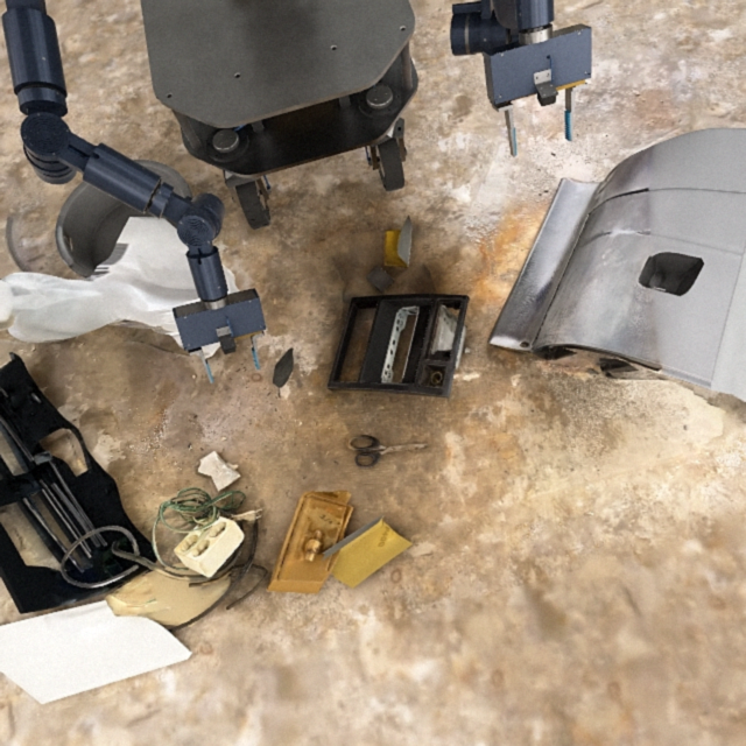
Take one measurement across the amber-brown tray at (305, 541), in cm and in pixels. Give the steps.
Physical size ≈ 20.7 cm
Edge pixels: (295, 591), (329, 492)
Apparent size = √((329 − 295)² + (591 − 492)²) = 105 px
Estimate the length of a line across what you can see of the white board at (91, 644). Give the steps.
Physical size ≈ 15.8 cm
Edge pixels: (82, 606), (101, 685)
Apparent size = √((101 − 82)² + (685 − 606)²) = 81 px
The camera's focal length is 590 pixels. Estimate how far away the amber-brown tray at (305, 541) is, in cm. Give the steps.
Depth = focal length × physical size ÷ apparent size = 590 × 20.7 ÷ 105 = 116.3 cm
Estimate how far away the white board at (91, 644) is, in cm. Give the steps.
Depth = focal length × physical size ÷ apparent size = 590 × 15.8 ÷ 81 = 115.1 cm
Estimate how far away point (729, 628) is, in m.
1.07
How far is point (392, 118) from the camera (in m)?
1.25
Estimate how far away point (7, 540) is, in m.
1.25
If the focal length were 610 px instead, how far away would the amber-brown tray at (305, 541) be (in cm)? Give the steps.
Depth = focal length × physical size ÷ apparent size = 610 × 20.7 ÷ 105 = 120.3 cm
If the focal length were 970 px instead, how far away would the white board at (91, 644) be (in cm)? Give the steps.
Depth = focal length × physical size ÷ apparent size = 970 × 15.8 ÷ 81 = 189.2 cm
